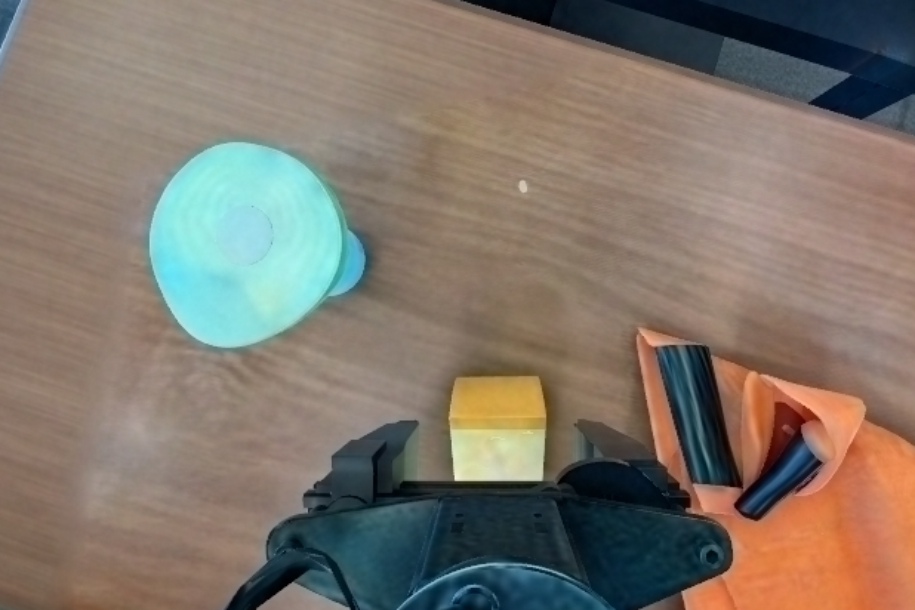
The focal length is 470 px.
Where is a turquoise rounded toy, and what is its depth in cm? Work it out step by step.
Position in the image: (252, 230)
Edge pixels: (158, 283), (335, 195)
Size in pixels = √((335 − 158)² + (283 − 195)²) = 198 px
Physical size ≈ 6.1 cm
Depth = focal length × physical size / size in pixels = 470 × 6.1 / 198 = 14.5 cm
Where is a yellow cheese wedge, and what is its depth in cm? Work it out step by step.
Position in the image: (507, 406)
Edge pixels: (450, 428), (546, 428)
Size in pixels = 546 − 450 = 96 px
Physical size ≈ 3.7 cm
Depth = focal length × physical size / size in pixels = 470 × 3.7 / 96 = 18.1 cm
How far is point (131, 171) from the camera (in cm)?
22.0
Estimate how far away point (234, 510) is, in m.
0.209
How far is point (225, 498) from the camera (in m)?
0.210
